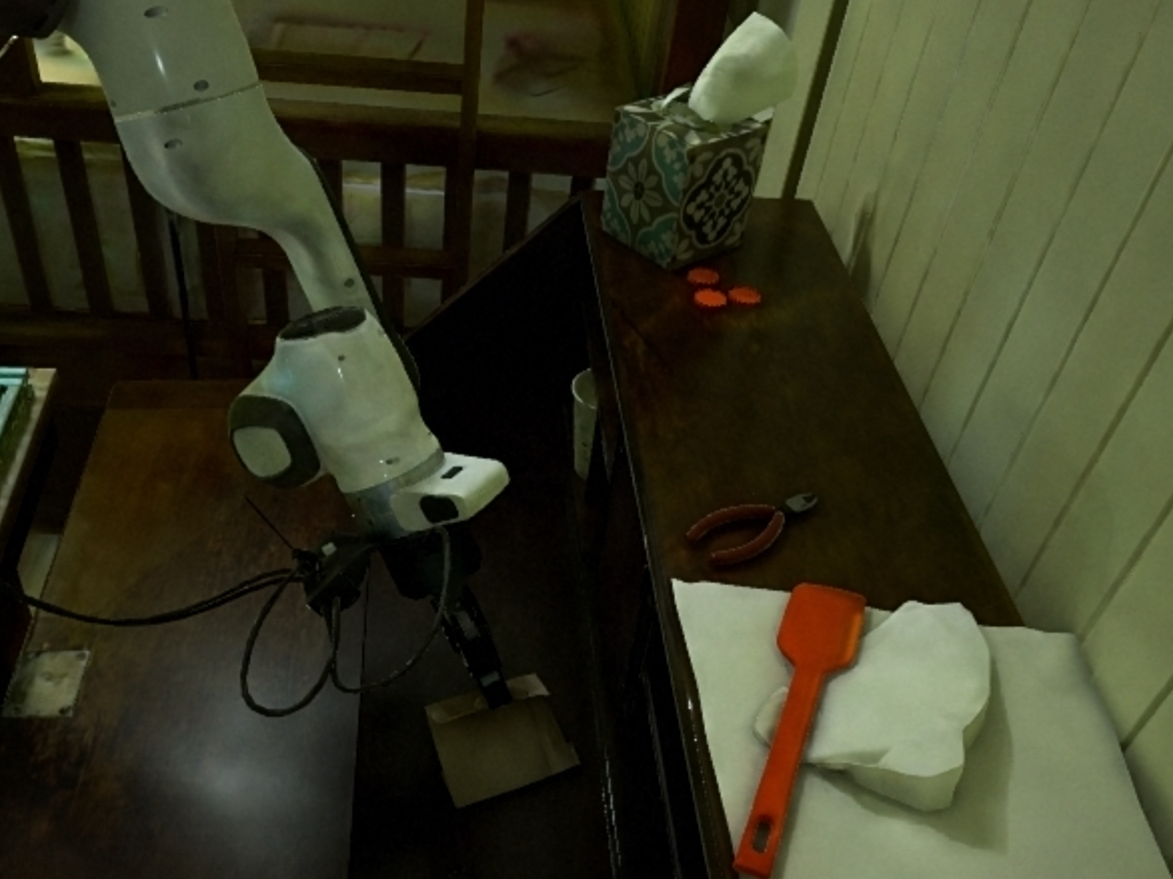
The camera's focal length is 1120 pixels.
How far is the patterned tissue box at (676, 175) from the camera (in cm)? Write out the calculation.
Real size ≈ 15.3 cm
Edge pixels: (608, 160), (752, 193)
Apparent size = sqrt((752 - 608)^2 + (193 - 160)^2) = 148 px
Distance = focal length * real size / apparent size = 1120 * 15.3 / 148 = 115.8 cm
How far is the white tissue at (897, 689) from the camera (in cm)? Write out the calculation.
Real size ≈ 9.8 cm
Edge pixels: (840, 668), (982, 722)
Apparent size = sqrt((982 - 840)^2 + (722 - 668)^2) = 152 px
Distance = focal length * real size / apparent size = 1120 * 9.8 / 152 = 72.2 cm
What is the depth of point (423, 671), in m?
1.091
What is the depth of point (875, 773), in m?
0.705
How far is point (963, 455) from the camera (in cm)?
98.0
